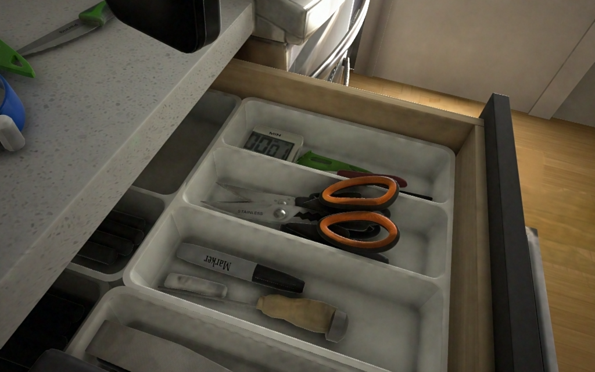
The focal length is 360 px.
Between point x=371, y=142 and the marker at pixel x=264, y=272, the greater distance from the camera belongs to point x=371, y=142.
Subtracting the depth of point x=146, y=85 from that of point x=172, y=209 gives 5.3 cm.
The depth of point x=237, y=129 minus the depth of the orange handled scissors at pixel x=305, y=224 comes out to 10.4 cm.
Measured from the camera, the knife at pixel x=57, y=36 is 33.9 cm away.
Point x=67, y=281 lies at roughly 32.8 cm from the camera.
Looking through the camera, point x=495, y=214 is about 32.5 cm away.
